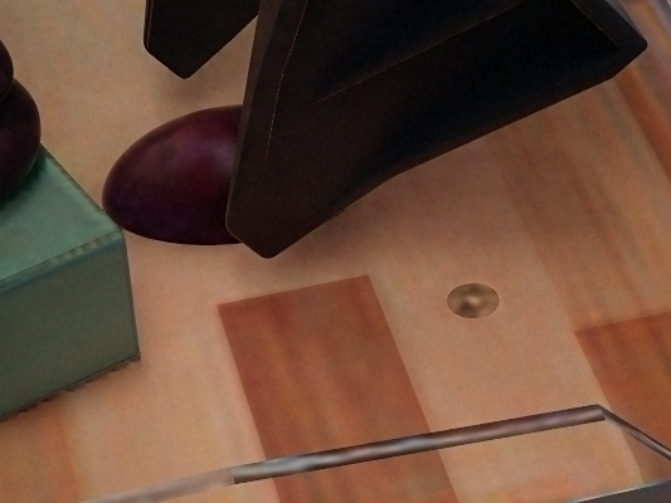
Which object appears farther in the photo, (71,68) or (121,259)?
(71,68)

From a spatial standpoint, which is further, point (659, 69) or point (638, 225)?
point (659, 69)

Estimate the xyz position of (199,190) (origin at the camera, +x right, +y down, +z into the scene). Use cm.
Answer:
(-2.5, -1.1, 47.3)

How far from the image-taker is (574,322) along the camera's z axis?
0.455 meters

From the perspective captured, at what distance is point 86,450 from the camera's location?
1.433 feet

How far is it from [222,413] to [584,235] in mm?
78

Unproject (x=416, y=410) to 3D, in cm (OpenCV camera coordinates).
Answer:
(1.4, 2.7, 44.0)

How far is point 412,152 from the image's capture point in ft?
1.462

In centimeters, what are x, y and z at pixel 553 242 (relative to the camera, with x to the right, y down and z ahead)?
(4.0, -0.2, 47.2)

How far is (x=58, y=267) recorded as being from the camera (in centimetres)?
43.1

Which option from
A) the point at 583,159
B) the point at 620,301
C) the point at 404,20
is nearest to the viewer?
the point at 404,20

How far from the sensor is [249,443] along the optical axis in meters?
0.436

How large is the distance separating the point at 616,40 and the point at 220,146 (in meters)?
0.086

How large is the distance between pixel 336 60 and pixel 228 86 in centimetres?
8.3

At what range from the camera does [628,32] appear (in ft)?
1.389

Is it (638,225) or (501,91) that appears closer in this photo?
(501,91)

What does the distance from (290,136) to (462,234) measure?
0.049 meters

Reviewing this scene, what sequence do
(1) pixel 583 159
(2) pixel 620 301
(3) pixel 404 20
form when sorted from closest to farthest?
(3) pixel 404 20, (2) pixel 620 301, (1) pixel 583 159

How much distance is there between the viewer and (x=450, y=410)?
1.443ft

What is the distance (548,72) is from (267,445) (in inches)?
3.11

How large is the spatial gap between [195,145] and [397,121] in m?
0.047

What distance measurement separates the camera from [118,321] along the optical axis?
1.461 ft

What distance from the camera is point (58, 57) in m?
0.523
